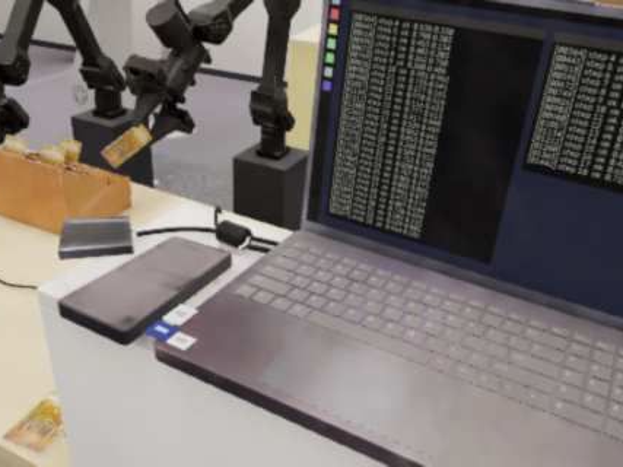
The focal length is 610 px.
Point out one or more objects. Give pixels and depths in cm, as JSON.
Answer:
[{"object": "wooden card organizer box", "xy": [9, 196], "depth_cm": 110.9}]

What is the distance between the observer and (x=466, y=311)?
50.7 cm

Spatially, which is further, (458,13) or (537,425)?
(458,13)

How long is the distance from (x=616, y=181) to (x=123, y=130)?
1.390 meters

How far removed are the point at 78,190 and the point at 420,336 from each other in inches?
30.70

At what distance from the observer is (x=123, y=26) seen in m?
2.612

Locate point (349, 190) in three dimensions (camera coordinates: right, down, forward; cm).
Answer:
(3.6, -4.1, 58.5)

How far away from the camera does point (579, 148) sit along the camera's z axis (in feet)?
1.552

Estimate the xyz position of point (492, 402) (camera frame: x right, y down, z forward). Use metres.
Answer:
(0.124, 0.115, 0.416)

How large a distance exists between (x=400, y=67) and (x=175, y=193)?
251.0cm

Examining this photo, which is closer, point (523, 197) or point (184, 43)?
point (523, 197)

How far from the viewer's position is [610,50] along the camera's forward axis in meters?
0.442

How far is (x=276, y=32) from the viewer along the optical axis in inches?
52.68

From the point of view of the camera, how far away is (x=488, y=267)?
541 millimetres

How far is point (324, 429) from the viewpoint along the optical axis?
39.7 centimetres

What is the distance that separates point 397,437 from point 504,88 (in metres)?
0.283

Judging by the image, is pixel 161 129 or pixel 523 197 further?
pixel 161 129

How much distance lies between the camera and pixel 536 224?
1.666ft
